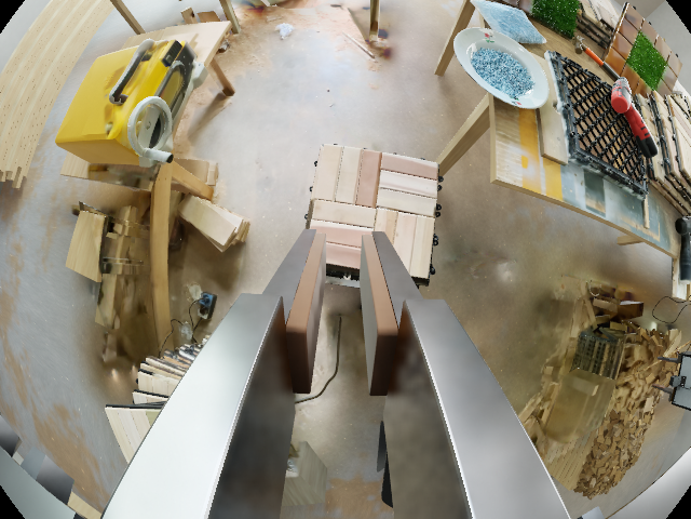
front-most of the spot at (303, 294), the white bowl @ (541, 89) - The spot at (303, 294)
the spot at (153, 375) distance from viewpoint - 0.529 m
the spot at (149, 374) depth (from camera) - 0.529 m
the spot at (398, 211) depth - 0.630 m
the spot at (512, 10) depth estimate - 0.428 m
